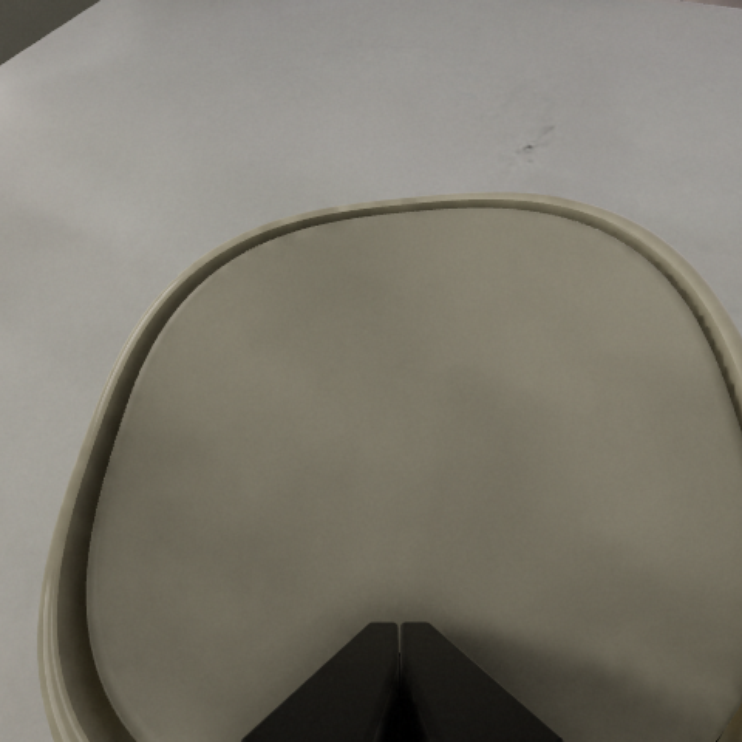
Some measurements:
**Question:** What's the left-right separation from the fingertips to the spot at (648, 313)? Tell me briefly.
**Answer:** 0.048m to the right, more or less.

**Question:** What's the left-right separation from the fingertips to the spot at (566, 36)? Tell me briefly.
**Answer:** 0.123m to the right, more or less.

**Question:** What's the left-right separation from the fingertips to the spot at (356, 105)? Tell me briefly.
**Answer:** 0.027m to the left, more or less.

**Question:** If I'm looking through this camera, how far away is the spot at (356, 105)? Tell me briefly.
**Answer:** 0.395m, roughly.

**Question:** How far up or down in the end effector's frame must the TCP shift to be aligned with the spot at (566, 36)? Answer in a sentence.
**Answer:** It's 0.266m up.

